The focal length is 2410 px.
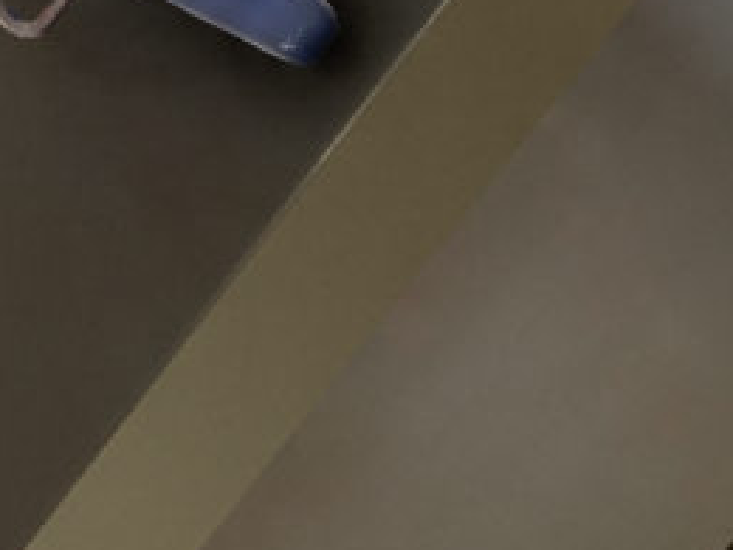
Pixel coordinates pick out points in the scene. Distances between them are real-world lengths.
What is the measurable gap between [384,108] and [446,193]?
1.6 cm

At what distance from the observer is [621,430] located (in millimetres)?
1112

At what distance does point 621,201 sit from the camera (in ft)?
3.448

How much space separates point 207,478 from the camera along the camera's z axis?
0.306m

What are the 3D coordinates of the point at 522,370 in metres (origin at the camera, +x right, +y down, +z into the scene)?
(0.068, 0.042, 1.070)

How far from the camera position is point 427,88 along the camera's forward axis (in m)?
0.294

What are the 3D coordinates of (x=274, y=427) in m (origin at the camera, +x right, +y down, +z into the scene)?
(-0.012, 0.019, 0.307)

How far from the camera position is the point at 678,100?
3.410ft

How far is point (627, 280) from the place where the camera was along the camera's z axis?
1.073 meters

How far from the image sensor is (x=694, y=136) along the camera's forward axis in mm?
1053

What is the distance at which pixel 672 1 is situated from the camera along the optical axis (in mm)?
1014

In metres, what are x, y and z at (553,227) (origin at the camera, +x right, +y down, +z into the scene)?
(0.079, -0.020, 1.041)

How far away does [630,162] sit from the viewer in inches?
41.07

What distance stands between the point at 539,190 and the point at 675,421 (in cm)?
15.6

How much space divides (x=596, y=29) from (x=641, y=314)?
79.1cm
